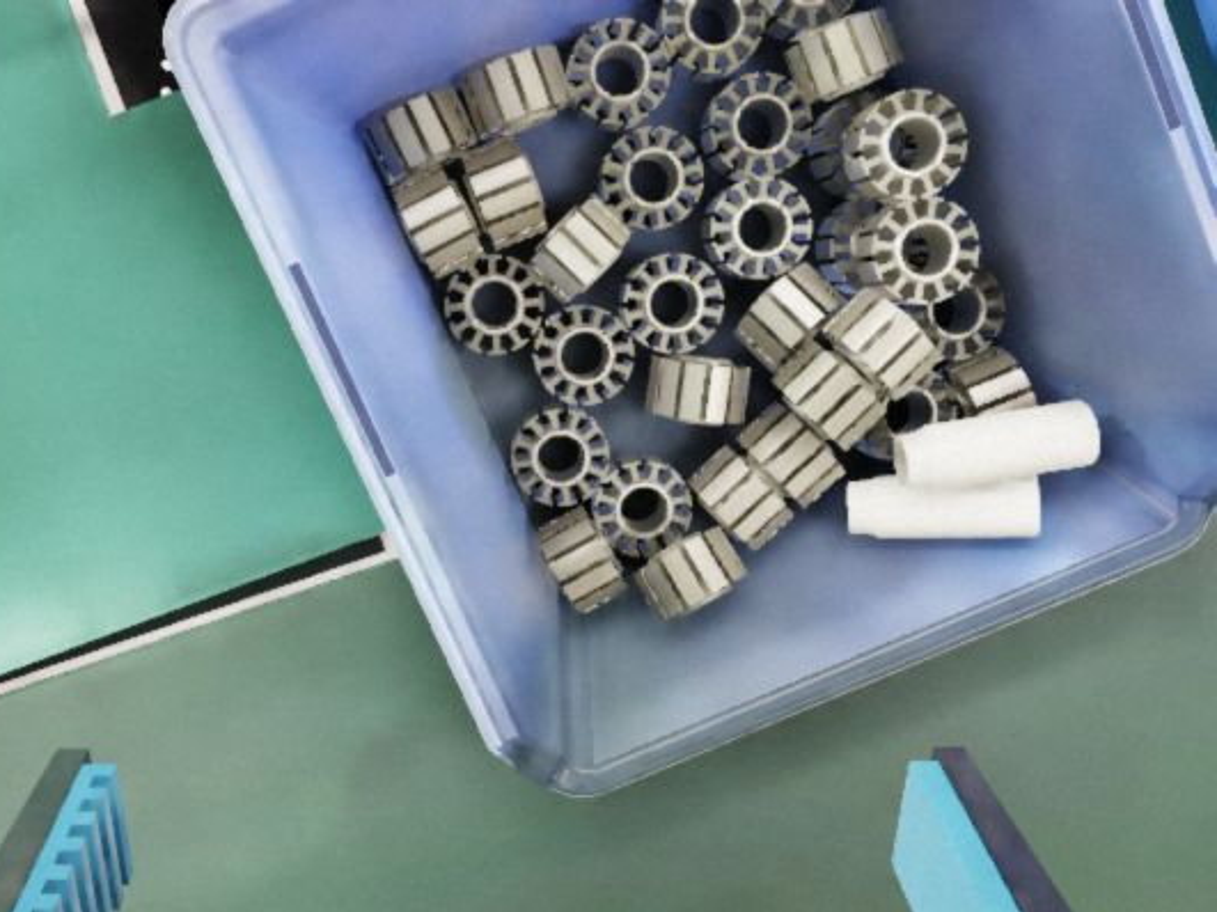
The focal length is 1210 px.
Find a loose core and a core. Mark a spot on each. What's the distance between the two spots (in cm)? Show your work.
Loose core: at (869, 326), depth ≈ 19.6 cm
Core: at (571, 250), depth ≈ 20.3 cm
Gap across the image ≈ 5.0 cm
Depth gap = 20.3 − 19.6 = 0.7 cm
Distance = √(gap across the image² + depth gap²) = √(5.0² + 0.7²) = 5.0 cm
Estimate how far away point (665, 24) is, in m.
0.204
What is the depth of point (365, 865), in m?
0.240
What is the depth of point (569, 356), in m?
0.223
